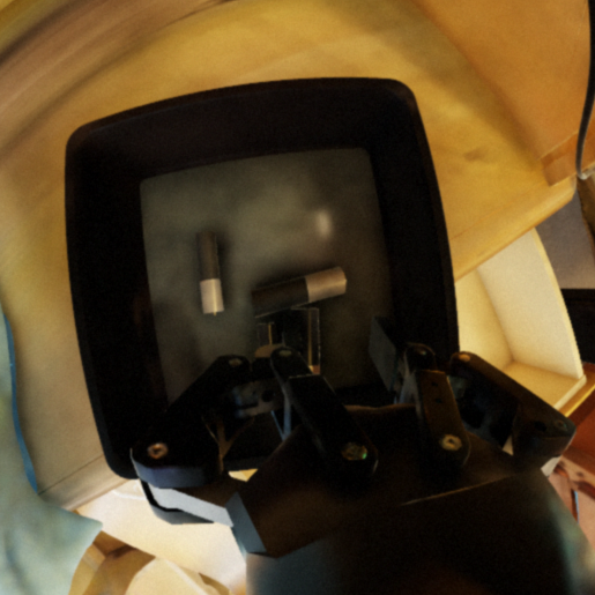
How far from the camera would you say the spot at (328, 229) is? 186 millimetres
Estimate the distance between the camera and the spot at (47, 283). 174 millimetres
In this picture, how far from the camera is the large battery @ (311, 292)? 171 millimetres
